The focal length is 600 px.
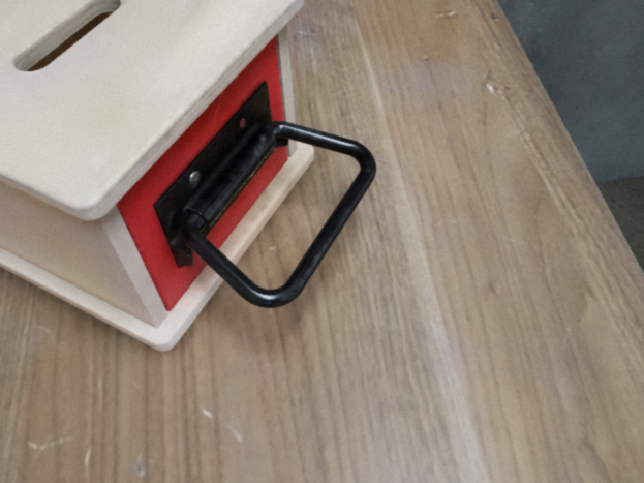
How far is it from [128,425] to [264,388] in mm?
62

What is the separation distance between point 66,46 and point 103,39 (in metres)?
0.083

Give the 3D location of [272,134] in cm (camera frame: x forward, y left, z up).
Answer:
(29.2, 2.4, 5.2)

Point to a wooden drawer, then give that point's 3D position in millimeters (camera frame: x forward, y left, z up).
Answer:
(173,190), at (251, 62, 21)

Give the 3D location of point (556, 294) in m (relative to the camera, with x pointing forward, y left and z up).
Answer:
(0.303, -0.118, -0.027)

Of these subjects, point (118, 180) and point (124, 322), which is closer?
point (118, 180)

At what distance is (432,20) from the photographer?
0.443 meters

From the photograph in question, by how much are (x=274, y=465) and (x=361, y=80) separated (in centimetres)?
25.7

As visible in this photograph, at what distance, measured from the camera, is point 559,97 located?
4.119ft

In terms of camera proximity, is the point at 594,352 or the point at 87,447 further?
the point at 594,352

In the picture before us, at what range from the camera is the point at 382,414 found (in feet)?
0.881

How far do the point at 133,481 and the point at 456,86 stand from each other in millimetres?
301

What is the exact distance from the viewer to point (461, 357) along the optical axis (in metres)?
0.284

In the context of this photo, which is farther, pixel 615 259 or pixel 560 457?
pixel 615 259

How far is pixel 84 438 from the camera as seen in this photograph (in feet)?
0.872

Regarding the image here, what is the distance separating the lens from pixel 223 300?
306 mm

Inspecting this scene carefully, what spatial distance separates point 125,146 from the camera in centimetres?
21.6

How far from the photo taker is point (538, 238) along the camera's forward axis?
1.061 ft
